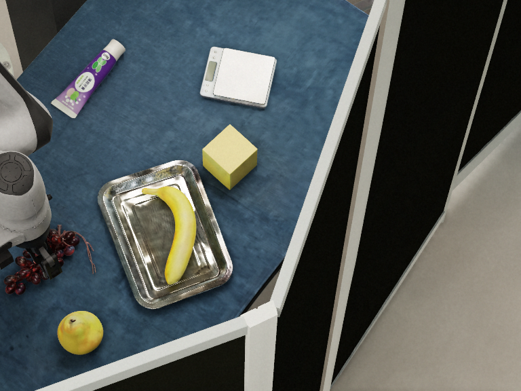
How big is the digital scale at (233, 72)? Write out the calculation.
Real span: about 12.6 cm
Opposite edges: (204, 70), (271, 83)
Apparent span = sqrt((271 - 204)^2 + (83 - 70)^2) = 68 px
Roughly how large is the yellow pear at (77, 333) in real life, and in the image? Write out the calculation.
Real span: about 7.6 cm
Opposite edges: (60, 342), (101, 322)
Apparent span = sqrt((101 - 60)^2 + (342 - 322)^2) = 46 px
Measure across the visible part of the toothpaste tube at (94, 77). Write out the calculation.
Real span: about 13.7 cm
Opposite edges: (61, 111), (114, 57)
Apparent span = sqrt((114 - 61)^2 + (111 - 57)^2) = 76 px
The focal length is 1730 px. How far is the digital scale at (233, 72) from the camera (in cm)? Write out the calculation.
Distance from the camera = focal length * real span / apparent span = 1730 * 12.6 / 68 = 320.6 cm
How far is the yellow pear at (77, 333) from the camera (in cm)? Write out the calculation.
Distance from the camera = focal length * real span / apparent span = 1730 * 7.6 / 46 = 285.8 cm
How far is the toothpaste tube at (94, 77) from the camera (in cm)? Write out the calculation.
Distance from the camera = focal length * real span / apparent span = 1730 * 13.7 / 76 = 311.9 cm
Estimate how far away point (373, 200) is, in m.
2.872
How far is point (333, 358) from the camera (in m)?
3.458
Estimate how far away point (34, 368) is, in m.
2.939
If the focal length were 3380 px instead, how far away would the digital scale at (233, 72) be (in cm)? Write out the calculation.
Distance from the camera = focal length * real span / apparent span = 3380 * 12.6 / 68 = 626.3 cm
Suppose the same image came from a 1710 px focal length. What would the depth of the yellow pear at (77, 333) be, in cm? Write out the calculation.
Distance from the camera = focal length * real span / apparent span = 1710 * 7.6 / 46 = 282.5 cm
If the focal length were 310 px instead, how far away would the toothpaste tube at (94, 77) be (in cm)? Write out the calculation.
Distance from the camera = focal length * real span / apparent span = 310 * 13.7 / 76 = 55.9 cm
